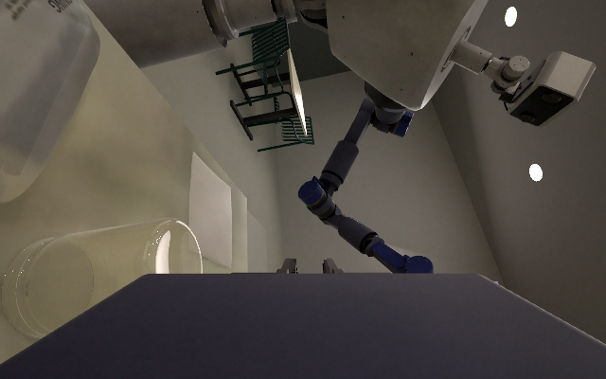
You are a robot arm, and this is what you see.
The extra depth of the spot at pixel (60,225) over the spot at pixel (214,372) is 251 mm.
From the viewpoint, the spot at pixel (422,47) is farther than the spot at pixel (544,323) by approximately 423 mm.
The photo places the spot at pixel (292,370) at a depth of 62 mm.
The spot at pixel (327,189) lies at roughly 863 mm from the camera.
